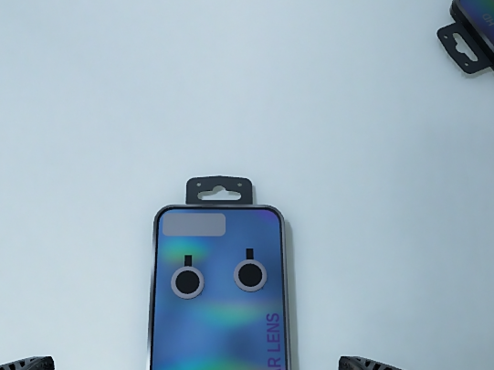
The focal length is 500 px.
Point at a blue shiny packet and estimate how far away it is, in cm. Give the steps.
Pixel: (201, 367)
Edge pixels: (149, 308), (288, 308)
Apparent size = 288 − 149 = 139 px
True size ≈ 5.5 cm
Distance = focal length × true size / apparent size = 500 × 5.5 / 139 = 19.8 cm
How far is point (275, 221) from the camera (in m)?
0.209
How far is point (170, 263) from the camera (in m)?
0.203
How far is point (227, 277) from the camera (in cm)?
20.1
